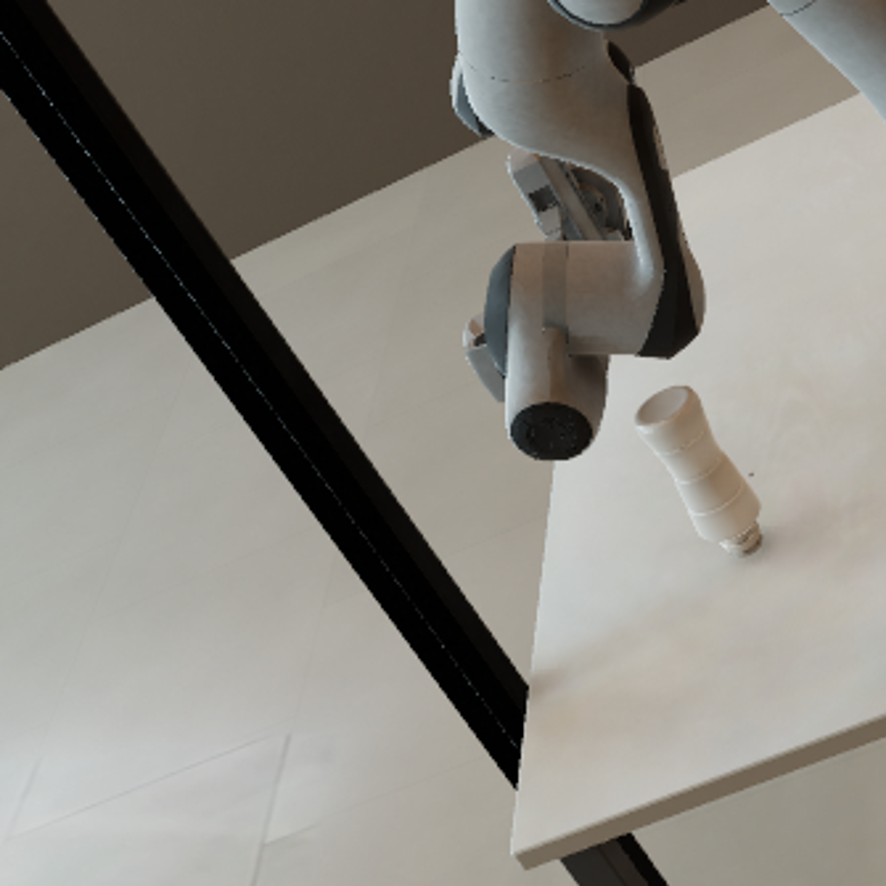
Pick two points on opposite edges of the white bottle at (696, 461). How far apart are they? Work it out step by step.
Actual span ≈ 18.3 cm
Edge pixels: (655, 394), (751, 552)
Apparent span = sqrt((751 - 655)^2 + (552 - 394)^2) = 185 px
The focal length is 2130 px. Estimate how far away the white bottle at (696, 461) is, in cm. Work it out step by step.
Depth = focal length * actual span / apparent span = 2130 * 18.3 / 185 = 210.7 cm
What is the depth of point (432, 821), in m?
3.206
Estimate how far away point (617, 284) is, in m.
1.756
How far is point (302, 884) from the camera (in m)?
3.239
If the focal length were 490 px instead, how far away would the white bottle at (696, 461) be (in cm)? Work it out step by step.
Depth = focal length * actual span / apparent span = 490 * 18.3 / 185 = 48.5 cm
